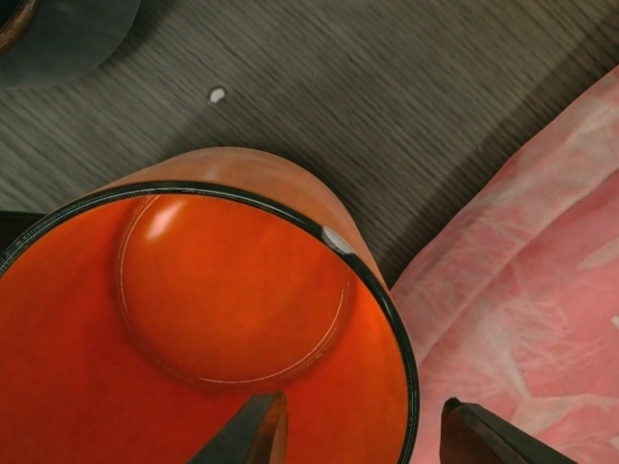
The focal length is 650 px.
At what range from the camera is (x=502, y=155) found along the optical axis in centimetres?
20.2

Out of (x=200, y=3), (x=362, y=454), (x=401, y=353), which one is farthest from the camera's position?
(x=200, y=3)

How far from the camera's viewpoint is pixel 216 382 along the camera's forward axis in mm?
211

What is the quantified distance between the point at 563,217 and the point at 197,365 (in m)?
0.120

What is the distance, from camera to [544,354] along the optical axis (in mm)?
170

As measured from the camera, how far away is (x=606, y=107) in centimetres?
17.2

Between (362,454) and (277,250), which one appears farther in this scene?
(277,250)

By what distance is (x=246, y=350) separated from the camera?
20.9cm

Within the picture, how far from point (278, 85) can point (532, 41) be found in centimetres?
7.7

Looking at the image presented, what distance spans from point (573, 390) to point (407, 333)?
0.080m

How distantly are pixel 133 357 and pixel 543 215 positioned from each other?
128 millimetres

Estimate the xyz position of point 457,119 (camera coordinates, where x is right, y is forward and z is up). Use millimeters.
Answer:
(46, 200, 34)

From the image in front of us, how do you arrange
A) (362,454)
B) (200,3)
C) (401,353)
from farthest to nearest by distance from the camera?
1. (200,3)
2. (362,454)
3. (401,353)

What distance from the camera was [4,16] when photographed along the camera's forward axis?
0.607 ft

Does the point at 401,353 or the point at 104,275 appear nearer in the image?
the point at 401,353

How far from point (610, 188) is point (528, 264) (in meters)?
0.028

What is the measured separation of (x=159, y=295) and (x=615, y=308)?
0.431 feet

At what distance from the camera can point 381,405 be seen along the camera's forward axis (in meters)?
0.147

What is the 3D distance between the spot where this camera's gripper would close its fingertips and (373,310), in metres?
0.055

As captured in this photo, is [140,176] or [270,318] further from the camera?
[270,318]

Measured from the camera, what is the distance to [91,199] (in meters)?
0.116

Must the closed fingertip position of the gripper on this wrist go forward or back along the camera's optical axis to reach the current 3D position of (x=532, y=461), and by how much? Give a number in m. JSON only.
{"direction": "back", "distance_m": 0.031}

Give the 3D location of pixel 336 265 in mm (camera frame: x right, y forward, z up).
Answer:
(8, 202, -10)

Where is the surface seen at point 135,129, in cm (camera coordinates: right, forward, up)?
(-5.4, 20.0, 3.2)

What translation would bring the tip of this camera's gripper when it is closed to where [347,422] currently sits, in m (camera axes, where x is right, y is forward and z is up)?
(0.001, 0.056, -0.022)

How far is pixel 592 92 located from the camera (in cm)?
17.7

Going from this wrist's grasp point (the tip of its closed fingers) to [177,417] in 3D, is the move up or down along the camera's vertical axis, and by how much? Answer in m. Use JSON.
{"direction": "down", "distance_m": 0.029}
